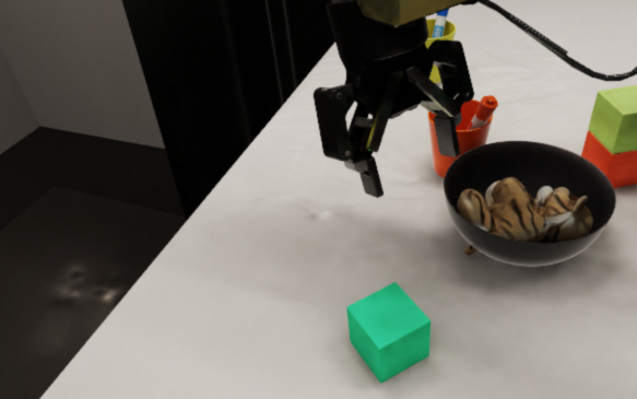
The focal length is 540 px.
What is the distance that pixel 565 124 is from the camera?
0.76 meters

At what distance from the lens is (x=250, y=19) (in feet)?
4.50

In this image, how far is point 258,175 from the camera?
29.07 inches

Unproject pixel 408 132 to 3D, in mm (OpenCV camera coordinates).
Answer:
(130, -97, 781)

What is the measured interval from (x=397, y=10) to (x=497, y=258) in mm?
309

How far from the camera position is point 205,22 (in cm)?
121.6

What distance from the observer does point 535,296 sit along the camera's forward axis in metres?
0.54

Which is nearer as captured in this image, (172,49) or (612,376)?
(612,376)

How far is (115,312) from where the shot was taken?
0.58m

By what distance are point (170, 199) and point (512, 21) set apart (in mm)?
2040

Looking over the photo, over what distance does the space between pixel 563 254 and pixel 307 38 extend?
4.325 ft

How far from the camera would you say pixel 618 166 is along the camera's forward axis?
0.62 m

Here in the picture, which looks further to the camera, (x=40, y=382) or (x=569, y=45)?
(x=40, y=382)

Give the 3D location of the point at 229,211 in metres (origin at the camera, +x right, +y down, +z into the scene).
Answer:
(-0.113, 0.015, 0.685)

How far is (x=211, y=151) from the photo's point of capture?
4.442 ft

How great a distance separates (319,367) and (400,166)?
31.7 centimetres

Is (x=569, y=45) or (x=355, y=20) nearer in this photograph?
(x=355, y=20)
